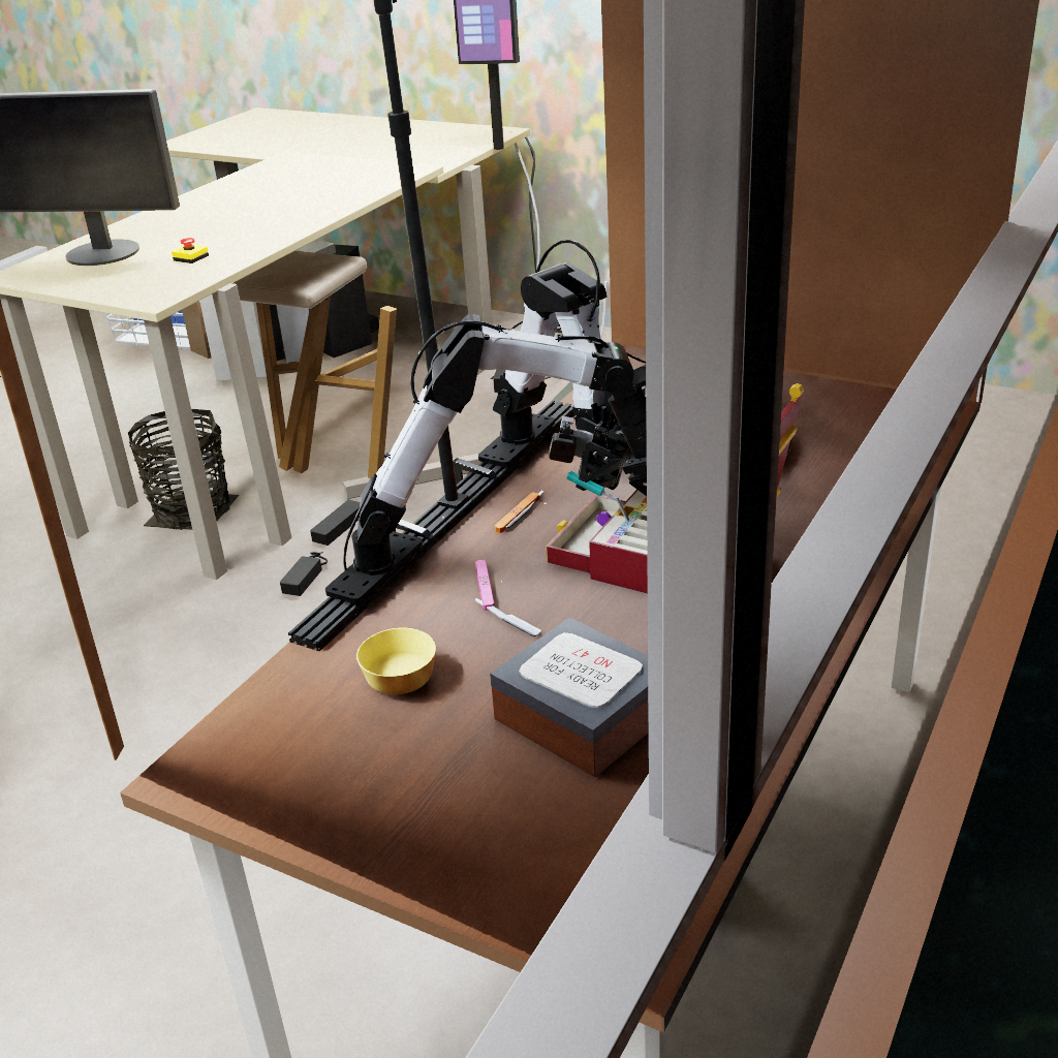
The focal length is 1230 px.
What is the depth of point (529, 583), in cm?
206.2
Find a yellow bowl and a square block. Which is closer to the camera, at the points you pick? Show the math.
Yellow bowl: pixel (376, 658), depth ≈ 188.8 cm
Square block: pixel (608, 728), depth ≈ 163.7 cm
Compare the depths: 163.7 < 188.8
Closer: square block
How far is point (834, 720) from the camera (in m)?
2.830
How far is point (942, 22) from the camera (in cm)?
220.9
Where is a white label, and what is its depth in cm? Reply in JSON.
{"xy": [574, 654], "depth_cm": 174.3}
